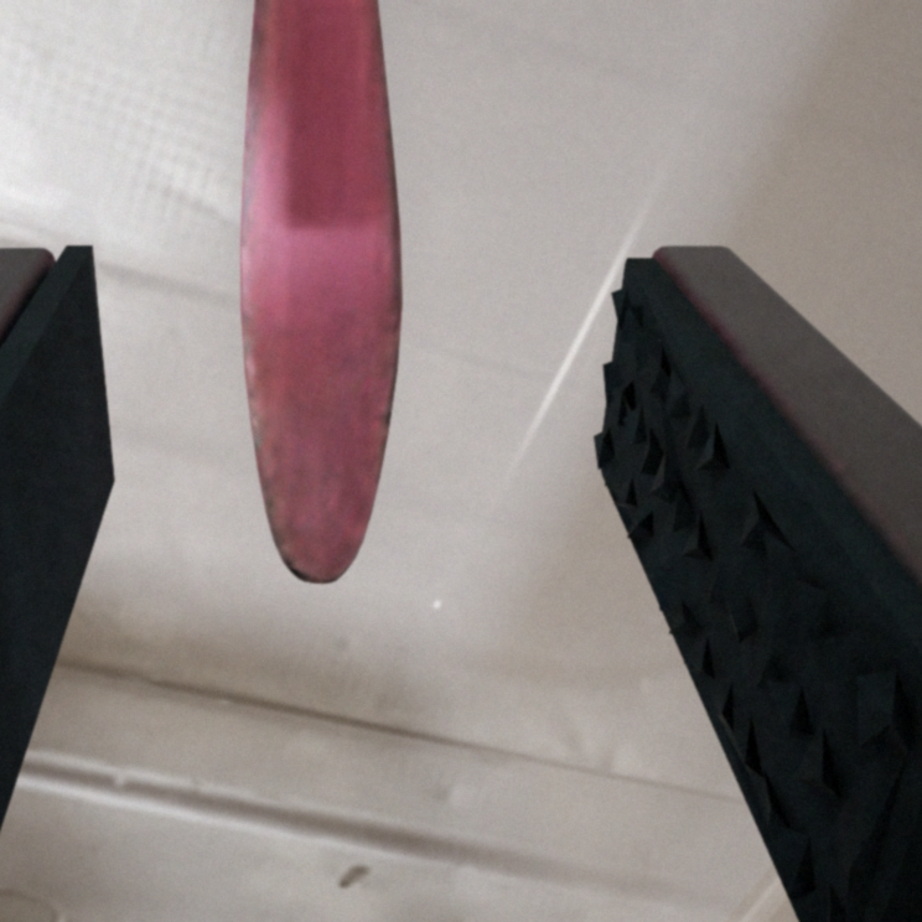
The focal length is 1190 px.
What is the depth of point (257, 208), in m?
0.14
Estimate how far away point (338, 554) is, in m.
0.17
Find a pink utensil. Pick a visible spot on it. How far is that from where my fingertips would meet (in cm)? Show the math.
Where the fingertips would meet: at (352, 367), depth ~ 9.4 cm
Pink utensil: at (331, 429), depth ~ 15.4 cm
Ahead = object depth - fingertip depth = 15.4 - 9.4 = 6.0 cm
Right of the fingertips ~ -0.1 cm
Down from the fingertips ~ 0.3 cm
Total distance = sqrt(ahead**2 + right**2 + down**2) = sqrt(6.0**2 + (-0.1)**2 + 0.3**2) = 6.0 cm
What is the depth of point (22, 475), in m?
0.07
